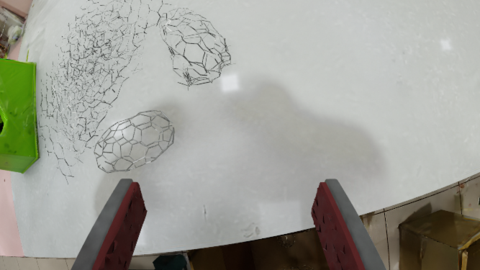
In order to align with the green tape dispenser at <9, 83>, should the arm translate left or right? left
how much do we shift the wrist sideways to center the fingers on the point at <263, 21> right 31 mm
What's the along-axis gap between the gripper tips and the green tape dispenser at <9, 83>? 170 mm
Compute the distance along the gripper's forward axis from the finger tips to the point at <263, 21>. 157 mm
